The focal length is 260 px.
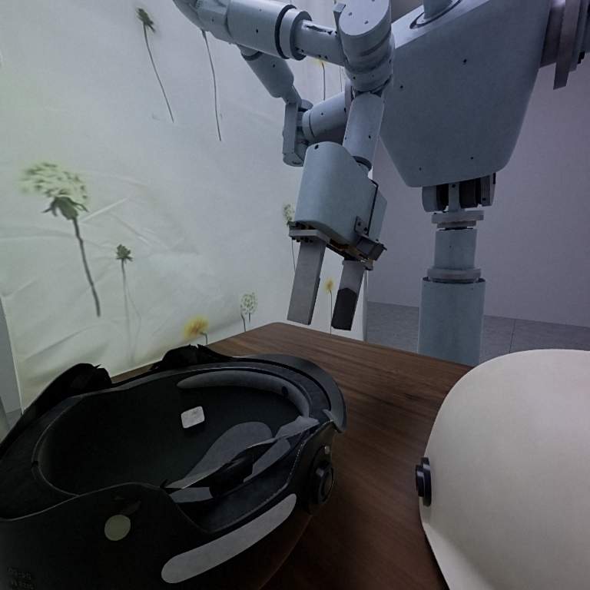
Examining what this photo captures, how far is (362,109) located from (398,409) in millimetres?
408

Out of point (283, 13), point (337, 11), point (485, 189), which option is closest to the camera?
point (337, 11)

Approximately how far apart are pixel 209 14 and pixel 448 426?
601 millimetres

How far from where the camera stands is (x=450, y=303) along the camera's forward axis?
2.321 feet

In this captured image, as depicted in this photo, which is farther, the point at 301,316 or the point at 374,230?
the point at 374,230

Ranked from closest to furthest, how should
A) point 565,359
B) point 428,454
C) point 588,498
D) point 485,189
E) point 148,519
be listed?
point 148,519
point 588,498
point 565,359
point 428,454
point 485,189

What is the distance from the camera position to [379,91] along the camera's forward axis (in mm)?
327

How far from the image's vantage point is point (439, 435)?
8.75 inches

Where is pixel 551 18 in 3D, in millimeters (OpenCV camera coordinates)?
(385, -414, 396)

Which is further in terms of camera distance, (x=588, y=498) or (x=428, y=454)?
(x=428, y=454)

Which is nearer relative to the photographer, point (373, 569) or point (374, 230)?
point (373, 569)

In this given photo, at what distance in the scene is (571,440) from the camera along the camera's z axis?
14.8cm

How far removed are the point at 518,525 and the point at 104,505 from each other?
21.3 centimetres

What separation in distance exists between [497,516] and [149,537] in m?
0.192

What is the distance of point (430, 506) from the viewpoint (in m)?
0.221

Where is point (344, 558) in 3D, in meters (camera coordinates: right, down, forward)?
(0.040, 0.214, 0.215)

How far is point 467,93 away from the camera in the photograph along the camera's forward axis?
46.6 cm

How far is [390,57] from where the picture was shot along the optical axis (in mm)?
293

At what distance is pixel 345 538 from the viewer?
22.9 cm

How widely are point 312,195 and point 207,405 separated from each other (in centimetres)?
25.9

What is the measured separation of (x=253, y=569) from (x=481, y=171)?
73.0 centimetres

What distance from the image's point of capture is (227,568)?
130mm

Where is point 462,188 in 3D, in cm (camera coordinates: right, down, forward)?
(42.0, -26.8, 66.6)
